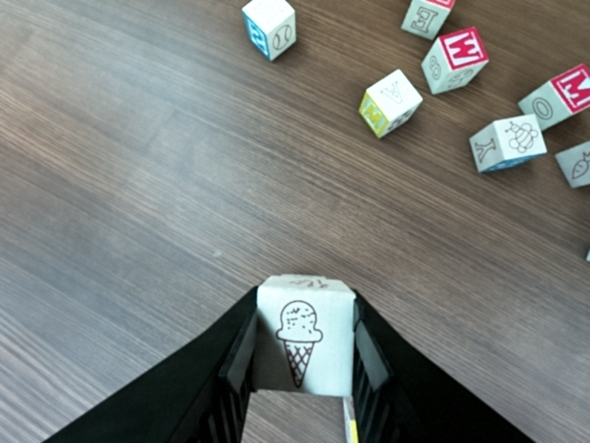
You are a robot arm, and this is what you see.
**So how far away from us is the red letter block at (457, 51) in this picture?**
The red letter block at (457, 51) sits about 7.8 inches away.

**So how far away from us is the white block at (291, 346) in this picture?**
The white block at (291, 346) sits about 3.1 inches away.

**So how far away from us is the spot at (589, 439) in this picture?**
The spot at (589, 439) sits about 7.5 inches away.

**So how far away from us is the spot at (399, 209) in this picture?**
The spot at (399, 209) sits about 8.5 inches away.

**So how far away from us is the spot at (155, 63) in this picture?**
The spot at (155, 63) sits about 9.5 inches away.

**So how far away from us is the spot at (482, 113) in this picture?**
The spot at (482, 113) sits about 8.8 inches away.

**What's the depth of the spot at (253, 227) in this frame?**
8.6 inches from the camera.

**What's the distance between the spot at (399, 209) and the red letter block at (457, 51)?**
Estimated: 5.0 inches.

